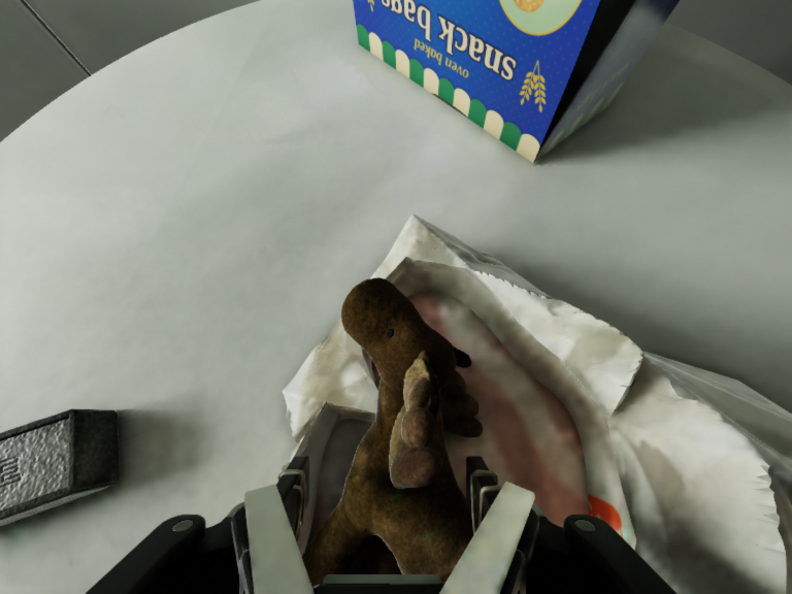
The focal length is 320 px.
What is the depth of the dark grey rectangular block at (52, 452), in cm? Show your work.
Physical size ≈ 5.2 cm
Edge pixels: (41, 418), (69, 501)
Size in pixels = √((69 − 41)² + (501 − 418)²) = 88 px
Distance from the camera = focal length × physical size ÷ size in pixels = 320 × 5.2 ÷ 88 = 18.9 cm
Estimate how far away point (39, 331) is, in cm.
24.9
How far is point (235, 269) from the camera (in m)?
0.264
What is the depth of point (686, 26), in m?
0.703
